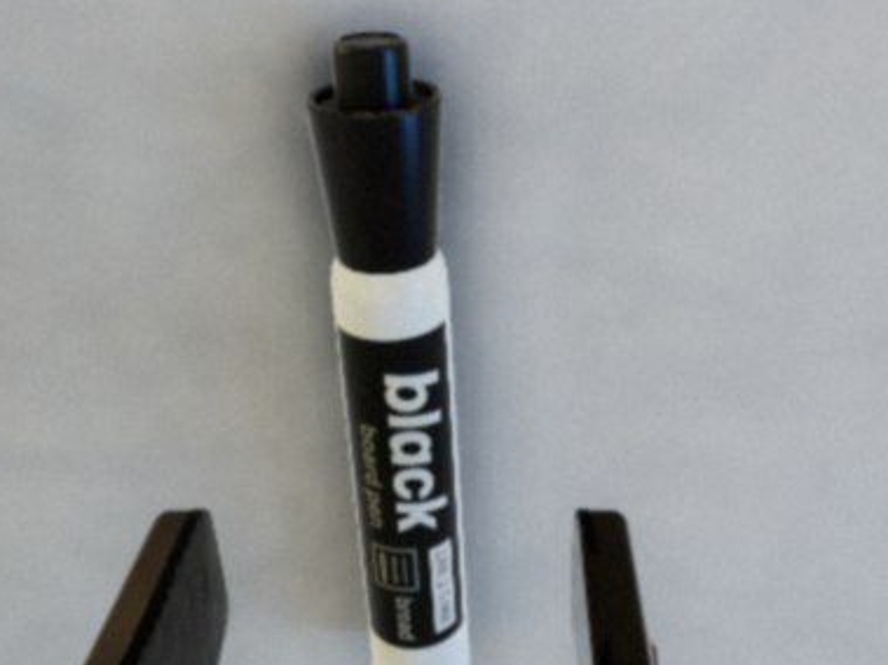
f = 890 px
I need the distance between the fingertips and the black marker near x=376, y=364.
~2.6 centimeters.
relative position of pixel x=378, y=158 wrt fingertips in gripper coords
0.2 centimeters to the left, 5.1 centimeters up, 1.7 centimeters forward.
